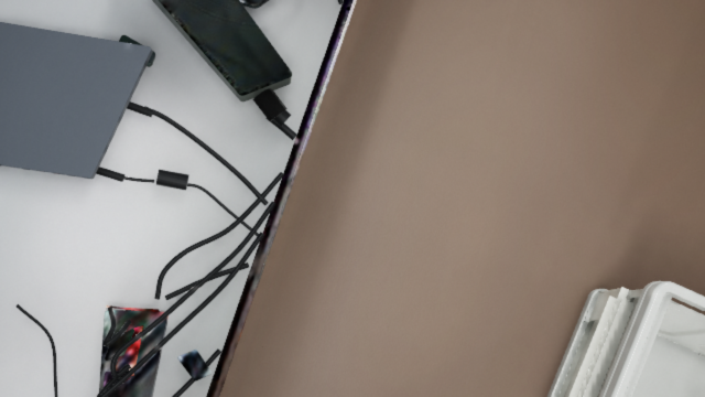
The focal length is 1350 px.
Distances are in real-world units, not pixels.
Based on this photo, what's the distance between the point at [99, 330] and the point at [670, 162]? Round it. Say it as you would aloud.
Answer:
two feet
Compute the depth of the big adapter at [219, 46] in camera coordinates. Round it. Say it as you would aloud.
Answer:
five feet
What is the distance between the camera and the point at [670, 162]? Round it. Say it as you would aloud.
Answer:
five feet
Report the depth value at the point at [227, 70]. Round it. Say it as you would aloud.
Answer:
five feet
how far away is the point at [451, 365] from the camera in this shot
Round it. Say it as you would aloud.
Answer:
five feet
Are the camera and the point at [136, 68] separated by more than 2.1 feet?
Answer:
yes
If I'm looking through this camera, how far away is the point at [99, 330]? Round it. Say it as you would aloud.
Answer:
five feet
What's the as-the-crow-flies distance from the point at [136, 68] to the point at [683, 61]? Round it. Say it as you would aloud.
Answer:
two feet
